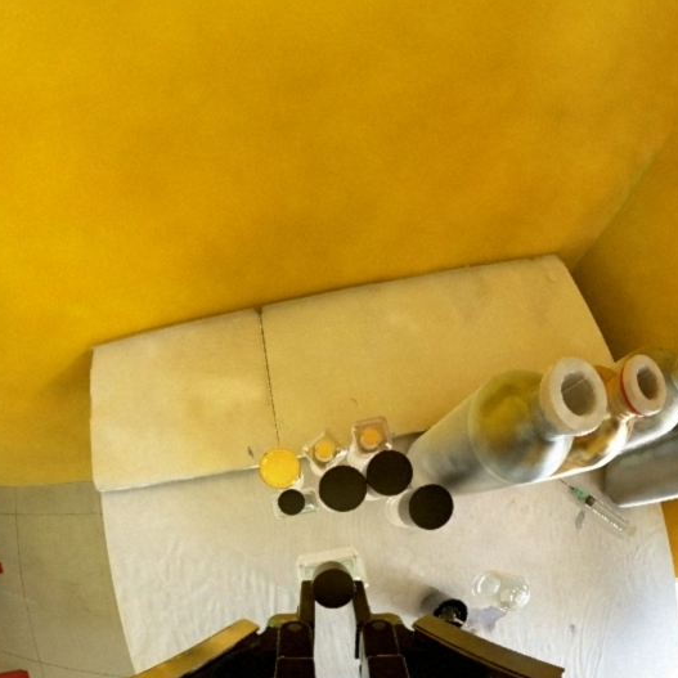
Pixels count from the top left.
Give the lateral move that would center the gripper on the silver canister @ column 627, row 475. Reply in plain English.
About 12.3in right, I think.
depth from camera for the silver canister @ column 627, row 475
Reply in plain English.
It's 10.4in away.
